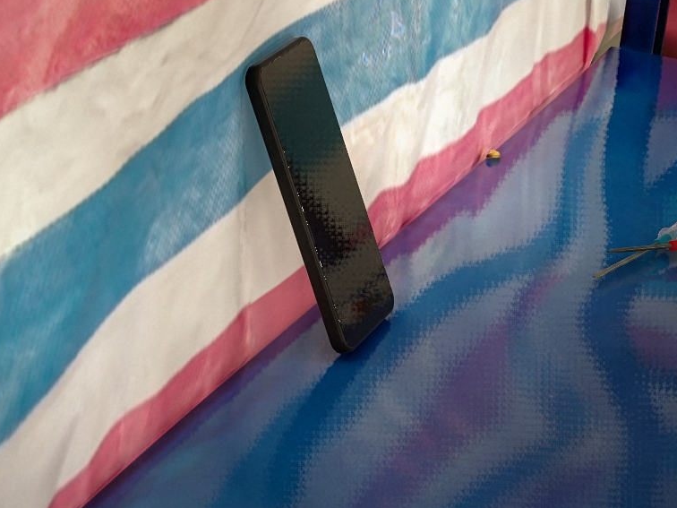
What's the camera depth reading for the red collared clear screwdriver located at column 672, row 246?
Answer: 4.8ft
What's the camera's distance to the spot at pixel column 310, row 82?
Answer: 4.3ft
Please tell me the depth of the spot at pixel column 460, row 315 as seen from the camera.
Answer: 4.5ft
